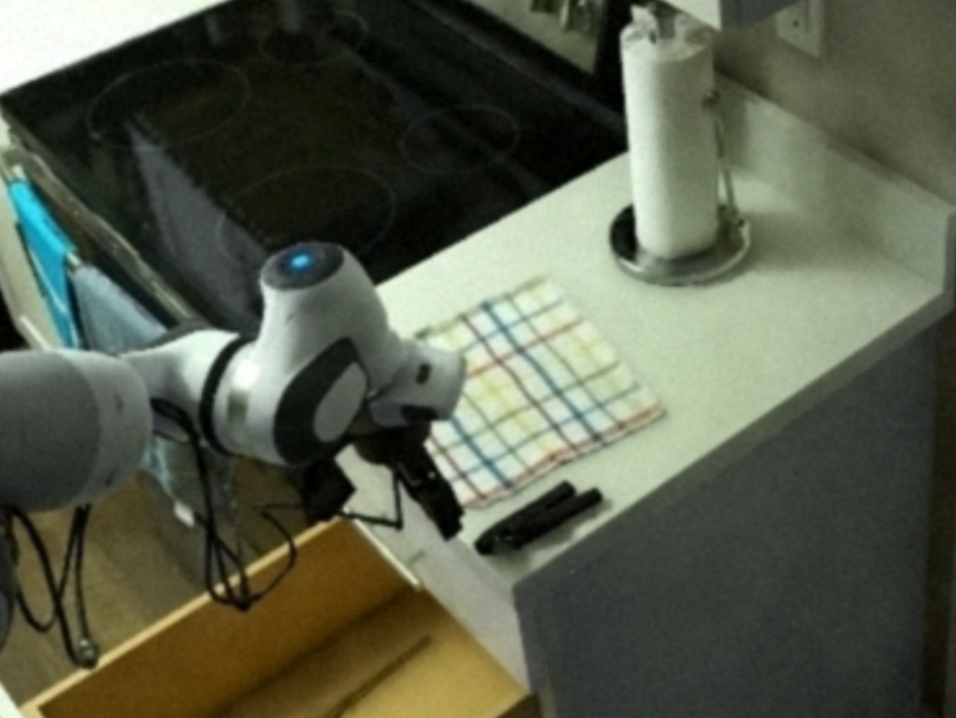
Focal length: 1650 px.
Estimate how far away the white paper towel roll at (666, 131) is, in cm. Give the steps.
Actual size ≈ 10.1 cm
Edges: (627, 133), (715, 129)
Size in pixels = √((715 − 627)² + (133 − 129)²) = 88 px
Depth = focal length × actual size / size in pixels = 1650 × 10.1 / 88 = 189.4 cm
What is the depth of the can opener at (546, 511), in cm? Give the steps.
Actual size ≈ 12.4 cm
Edges: (478, 551), (584, 490)
Size in pixels = √((584 − 478)² + (551 − 490)²) = 122 px
Depth = focal length × actual size / size in pixels = 1650 × 12.4 / 122 = 167.7 cm
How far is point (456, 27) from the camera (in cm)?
243.7
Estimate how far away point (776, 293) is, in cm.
194.4
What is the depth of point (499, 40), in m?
2.381
